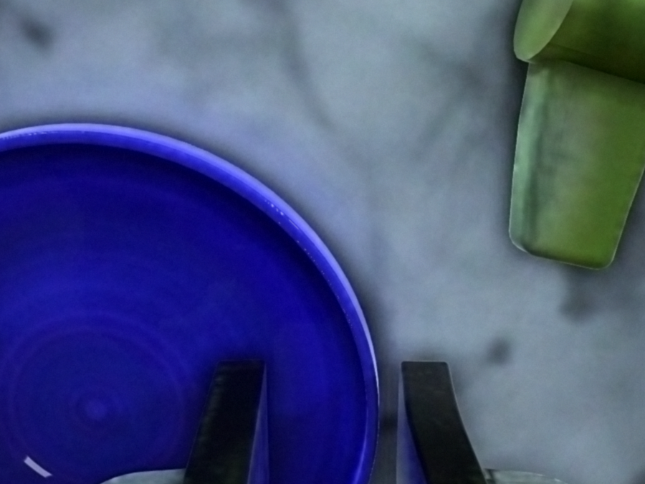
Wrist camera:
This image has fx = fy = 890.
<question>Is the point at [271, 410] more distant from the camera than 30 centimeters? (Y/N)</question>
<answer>N.</answer>
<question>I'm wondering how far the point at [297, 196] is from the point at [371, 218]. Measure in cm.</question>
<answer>1.1 centimeters.</answer>
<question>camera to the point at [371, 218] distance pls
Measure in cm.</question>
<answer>13.2 centimeters.</answer>
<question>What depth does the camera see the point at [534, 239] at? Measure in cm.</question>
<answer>11.4 centimeters.</answer>
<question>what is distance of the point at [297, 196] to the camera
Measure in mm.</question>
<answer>131 millimeters.</answer>
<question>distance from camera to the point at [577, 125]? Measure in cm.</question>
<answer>11.3 centimeters.</answer>
